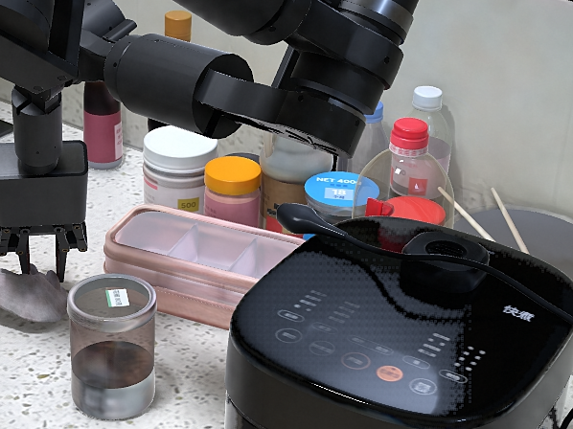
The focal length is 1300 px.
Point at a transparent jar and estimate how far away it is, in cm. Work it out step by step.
Pixel: (120, 377)
Opposite edges: (70, 369), (154, 366)
Apparent size = sqrt((154 - 70)^2 + (369 - 366)^2) = 84 px
Actual size: about 8.2 cm
Depth = focal length * actual size / apparent size = 1300 * 8.2 / 84 = 126.9 cm
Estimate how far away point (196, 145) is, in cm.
158.1
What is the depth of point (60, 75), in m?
0.743
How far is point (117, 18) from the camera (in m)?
1.200
